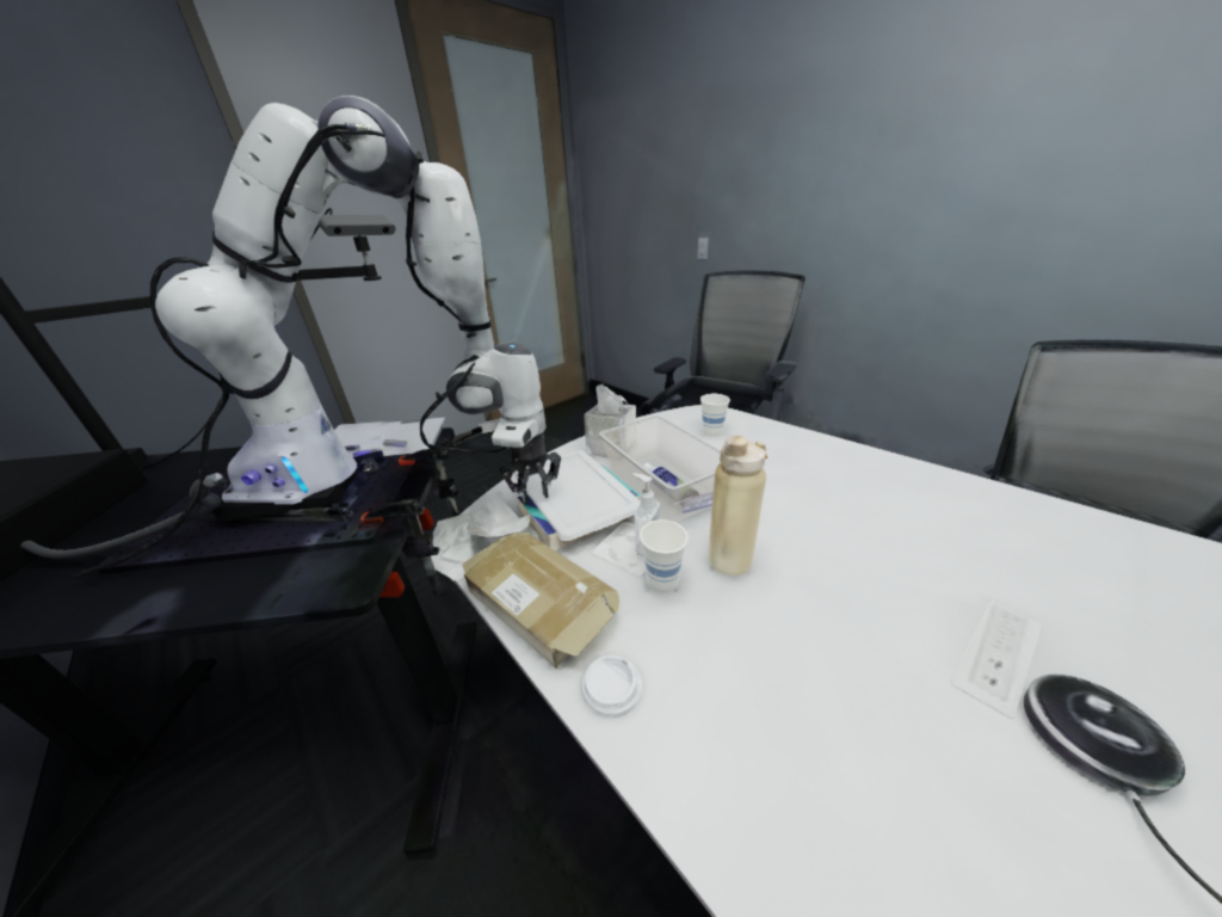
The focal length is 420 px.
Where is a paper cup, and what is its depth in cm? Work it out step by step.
Position in the image: (665, 574)
Edges: (661, 519), (672, 591)
Apparent size = √((672 − 661)² + (591 − 519)²) = 73 px
Real size ≈ 13.4 cm
Depth = focal length × real size ÷ apparent size = 420 × 13.4 ÷ 73 = 77.1 cm
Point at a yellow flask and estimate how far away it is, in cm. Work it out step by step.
Position in the image: (732, 504)
Edges: (711, 518), (758, 522)
Apparent size = √((758 − 711)² + (522 − 518)²) = 47 px
Real size ≈ 8.3 cm
Depth = focal length × real size ÷ apparent size = 420 × 8.3 ÷ 47 = 74.2 cm
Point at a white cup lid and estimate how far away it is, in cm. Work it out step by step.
Position in the image: (615, 676)
Edges: (579, 686), (641, 686)
Apparent size = 641 − 579 = 62 px
Real size ≈ 9.2 cm
Depth = focal length × real size ÷ apparent size = 420 × 9.2 ÷ 62 = 62.3 cm
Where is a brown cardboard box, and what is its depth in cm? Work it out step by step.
Position in the image: (529, 588)
Edges: (507, 624), (566, 557)
Apparent size = √((566 − 507)² + (624 − 557)²) = 89 px
Real size ≈ 15.8 cm
Depth = focal length × real size ÷ apparent size = 420 × 15.8 ÷ 89 = 74.6 cm
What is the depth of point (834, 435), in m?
2.30
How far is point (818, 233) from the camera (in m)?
1.99
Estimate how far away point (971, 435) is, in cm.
185.3
